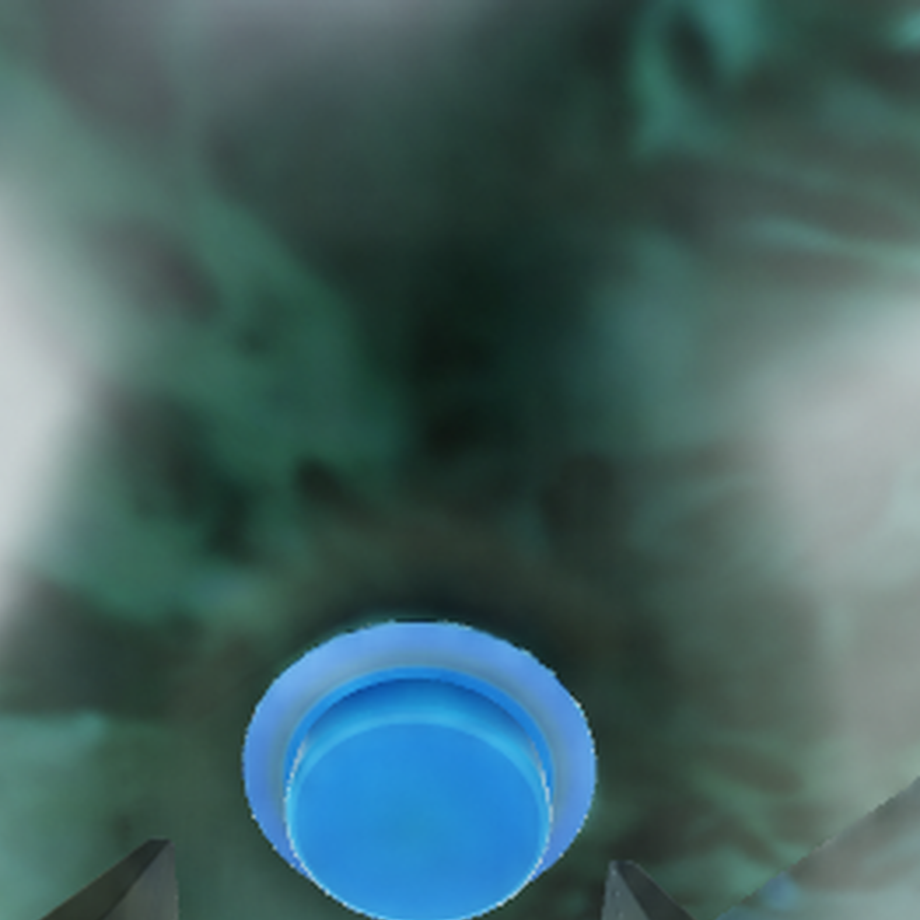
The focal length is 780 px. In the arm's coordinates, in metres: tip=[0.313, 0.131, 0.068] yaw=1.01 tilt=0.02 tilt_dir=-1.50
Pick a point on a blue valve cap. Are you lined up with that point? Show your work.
Blue valve cap: pixel (435, 764)
Going straight down, the gripper lands at: (390, 848)
Gap right in the picture ~ 0.006 m
Gap up in the picture ~ 0.015 m
Picture right, in the arm's axes = (cos(yaw), sin(yaw)) = (cos(1.01), sin(1.01)) = (0.532, 0.847)
Picture up, in the arm's axes = (-sin(yaw), cos(yaw)) = (-0.847, 0.532)
Move = gap right * picture right + gap up * picture up = 0.006 * (0.532, 0.847) + 0.015 * (-0.847, 0.532) = (-0.010, 0.013) m
Goal = tip + move = (0.313, 0.131) + (-0.010, 0.013) = (0.303, 0.144) m
Distance to move = sqrt((-0.010)**2 + 0.013**2) = 0.016 m
Lined up (within 0.02 m)? 0.016 < 0.02, so yes
